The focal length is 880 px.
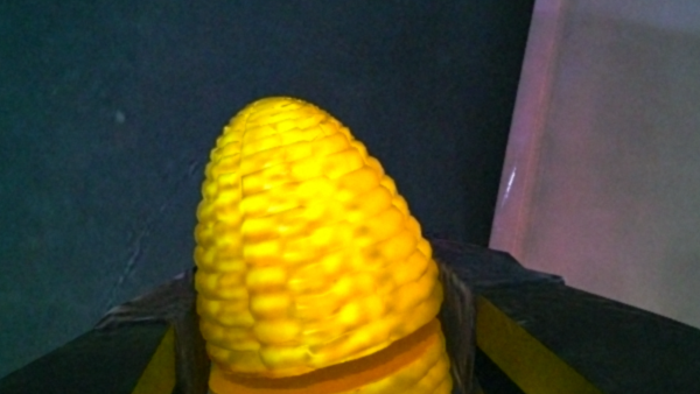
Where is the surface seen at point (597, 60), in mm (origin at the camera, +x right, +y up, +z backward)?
(73, 40, -258)

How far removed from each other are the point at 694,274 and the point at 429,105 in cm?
8.9

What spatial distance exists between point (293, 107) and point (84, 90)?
0.125 metres

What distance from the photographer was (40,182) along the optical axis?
0.233 meters

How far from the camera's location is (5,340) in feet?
0.738

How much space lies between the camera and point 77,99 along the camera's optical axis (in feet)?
0.781

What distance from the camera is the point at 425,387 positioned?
129 mm

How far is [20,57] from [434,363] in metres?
0.160

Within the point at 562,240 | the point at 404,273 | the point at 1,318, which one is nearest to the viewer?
the point at 404,273

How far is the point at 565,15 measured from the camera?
0.255 meters

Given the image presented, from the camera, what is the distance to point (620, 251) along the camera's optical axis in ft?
0.815

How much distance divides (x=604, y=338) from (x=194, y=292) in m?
0.067

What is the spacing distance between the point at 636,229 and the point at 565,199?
0.022 meters

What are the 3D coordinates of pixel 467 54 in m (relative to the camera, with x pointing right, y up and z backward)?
(0.034, 0.041, -0.255)

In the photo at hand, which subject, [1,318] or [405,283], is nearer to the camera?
[405,283]

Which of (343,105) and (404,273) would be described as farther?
(343,105)

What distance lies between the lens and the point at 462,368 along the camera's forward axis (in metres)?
0.139

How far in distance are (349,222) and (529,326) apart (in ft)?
0.099

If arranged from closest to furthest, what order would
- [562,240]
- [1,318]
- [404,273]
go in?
[404,273], [1,318], [562,240]

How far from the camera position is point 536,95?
24.1cm

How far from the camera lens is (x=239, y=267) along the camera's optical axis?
0.414 feet

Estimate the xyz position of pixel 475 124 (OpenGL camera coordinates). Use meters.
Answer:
(0.036, 0.021, -0.252)
